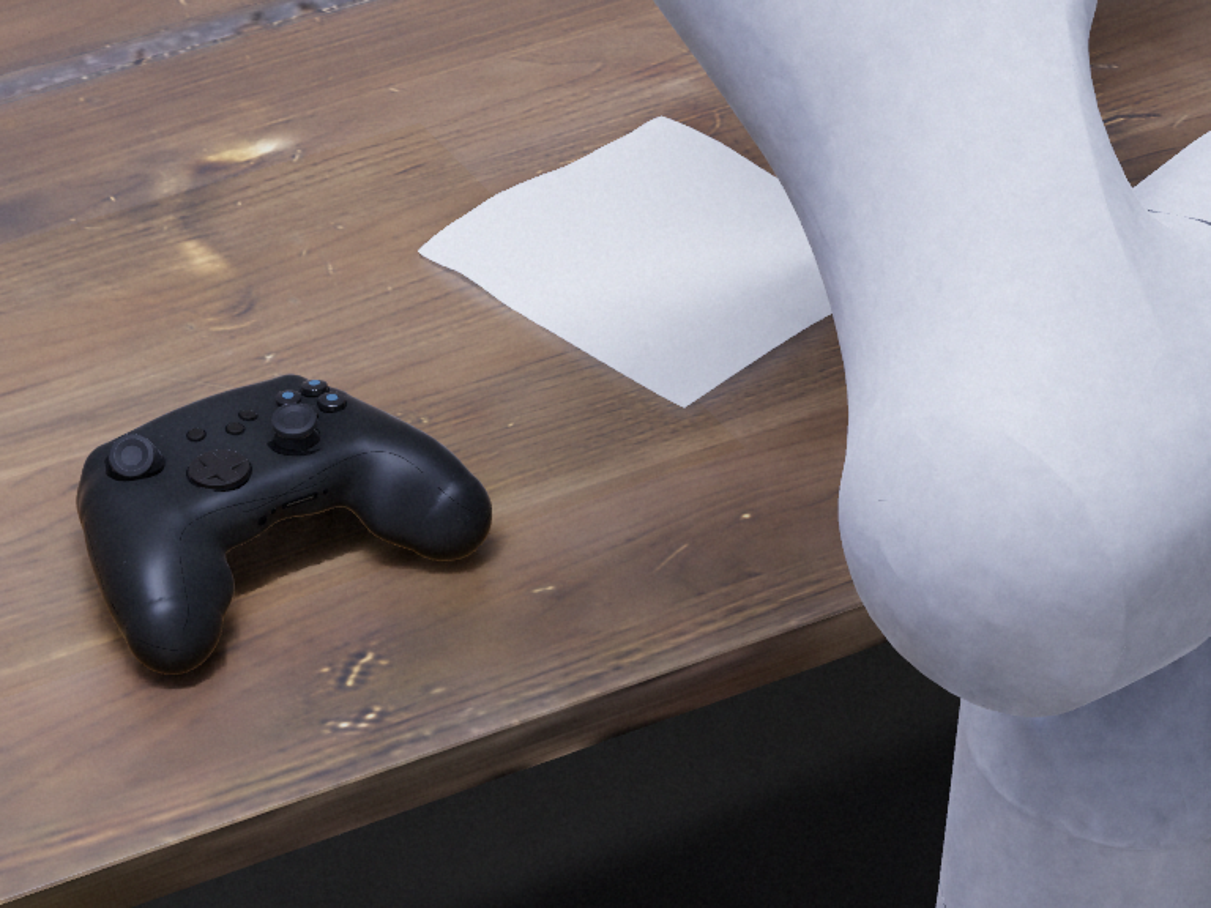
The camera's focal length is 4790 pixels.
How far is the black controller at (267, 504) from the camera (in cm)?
186.4
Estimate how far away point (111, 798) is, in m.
1.70
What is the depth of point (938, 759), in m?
3.07
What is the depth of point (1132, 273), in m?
1.28
